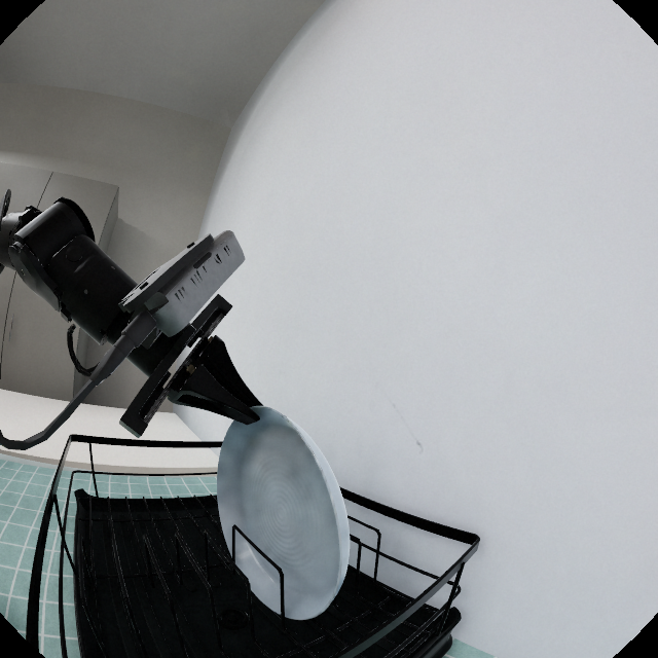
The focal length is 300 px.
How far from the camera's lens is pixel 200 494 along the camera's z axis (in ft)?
1.565

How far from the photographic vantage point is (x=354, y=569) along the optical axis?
259 mm

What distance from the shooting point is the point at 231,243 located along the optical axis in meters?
0.185

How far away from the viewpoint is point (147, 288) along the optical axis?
128 millimetres

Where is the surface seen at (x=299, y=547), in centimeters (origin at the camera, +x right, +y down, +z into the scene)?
(-2.3, 17.4, 19.4)

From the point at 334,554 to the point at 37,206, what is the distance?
6.307 ft

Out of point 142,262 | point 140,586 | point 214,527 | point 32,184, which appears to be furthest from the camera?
point 142,262

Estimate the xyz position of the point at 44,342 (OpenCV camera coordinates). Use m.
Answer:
(-1.403, 0.069, 1.003)

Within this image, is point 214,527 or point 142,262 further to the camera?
point 142,262

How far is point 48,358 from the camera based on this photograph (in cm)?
101.3

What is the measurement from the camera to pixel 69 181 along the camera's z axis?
1061 mm

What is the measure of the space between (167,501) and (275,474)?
288 millimetres

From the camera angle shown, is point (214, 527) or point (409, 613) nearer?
point (409, 613)

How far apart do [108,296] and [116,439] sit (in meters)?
0.292

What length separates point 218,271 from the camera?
173mm

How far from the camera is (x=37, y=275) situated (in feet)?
0.444

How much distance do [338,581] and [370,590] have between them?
16.6 cm
